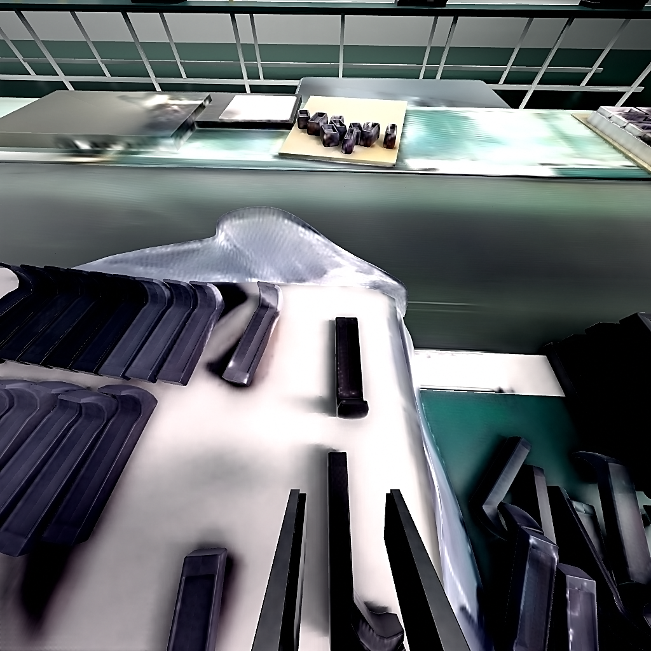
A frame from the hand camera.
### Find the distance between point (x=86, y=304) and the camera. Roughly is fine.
About 23 centimeters.

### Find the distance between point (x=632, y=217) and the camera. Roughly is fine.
About 49 centimeters.

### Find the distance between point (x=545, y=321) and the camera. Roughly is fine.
About 35 centimeters.

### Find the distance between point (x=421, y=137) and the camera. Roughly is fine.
About 67 centimeters.

